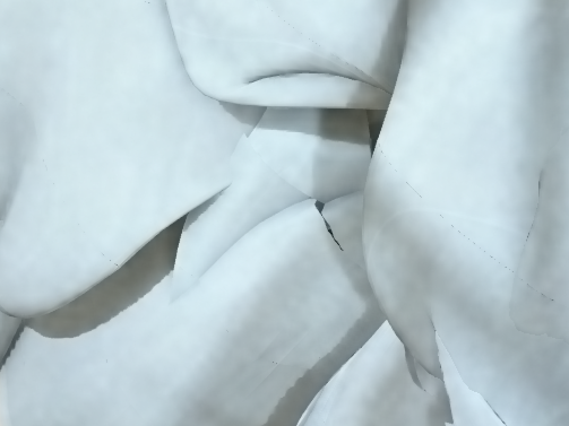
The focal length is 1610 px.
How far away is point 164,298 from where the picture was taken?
0.80 m

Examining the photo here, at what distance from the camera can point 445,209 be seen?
575mm

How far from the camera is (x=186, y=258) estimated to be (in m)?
0.77

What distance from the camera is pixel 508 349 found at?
58.7 centimetres

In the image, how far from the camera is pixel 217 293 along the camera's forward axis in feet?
2.49

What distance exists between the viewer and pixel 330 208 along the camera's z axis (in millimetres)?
696

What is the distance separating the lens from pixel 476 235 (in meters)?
0.57

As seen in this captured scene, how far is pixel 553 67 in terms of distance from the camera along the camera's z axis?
1.711 ft

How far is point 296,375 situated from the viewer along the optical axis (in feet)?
2.50
